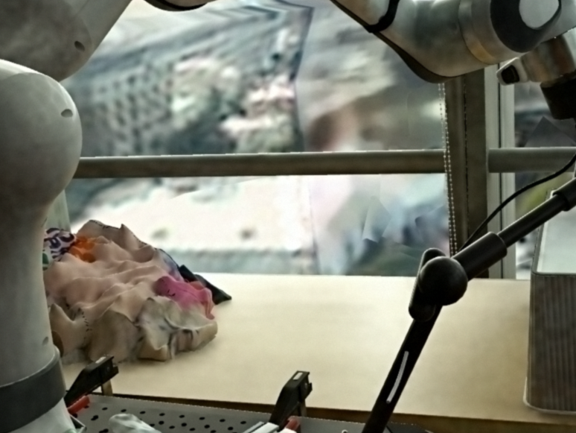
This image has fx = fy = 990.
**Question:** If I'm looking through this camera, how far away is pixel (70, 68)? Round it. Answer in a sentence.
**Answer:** Looking through the camera, pixel (70, 68) is about 32 inches away.

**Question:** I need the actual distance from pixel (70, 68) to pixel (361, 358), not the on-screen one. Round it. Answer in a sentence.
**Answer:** The distance separating pixel (70, 68) and pixel (361, 358) is roughly 25 inches.

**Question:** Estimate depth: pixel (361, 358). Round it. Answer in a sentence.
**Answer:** Measured from the camera, pixel (361, 358) is 51 inches away.

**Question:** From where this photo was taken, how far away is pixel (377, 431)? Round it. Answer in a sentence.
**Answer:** Pixel (377, 431) has a depth from the camera of 36 inches.

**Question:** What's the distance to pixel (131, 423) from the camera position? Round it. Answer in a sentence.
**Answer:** The distance between the lens and pixel (131, 423) is 41 inches.

